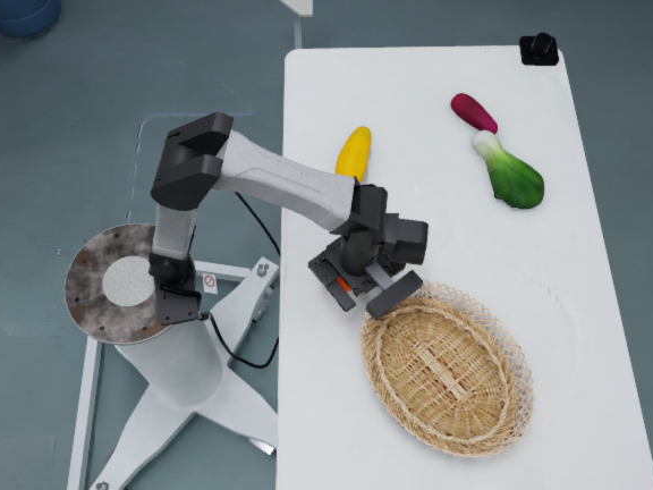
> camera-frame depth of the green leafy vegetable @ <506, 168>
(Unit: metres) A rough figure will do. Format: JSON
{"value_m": 1.2}
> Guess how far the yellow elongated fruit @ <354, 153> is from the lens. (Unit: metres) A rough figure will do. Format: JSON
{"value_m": 1.2}
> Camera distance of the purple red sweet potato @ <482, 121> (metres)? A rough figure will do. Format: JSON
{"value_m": 1.3}
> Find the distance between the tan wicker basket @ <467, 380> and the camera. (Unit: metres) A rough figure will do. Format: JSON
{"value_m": 1.1}
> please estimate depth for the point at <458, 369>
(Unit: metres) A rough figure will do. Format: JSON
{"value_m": 1.1}
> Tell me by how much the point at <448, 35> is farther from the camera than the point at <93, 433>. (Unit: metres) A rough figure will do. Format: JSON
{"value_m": 0.6}
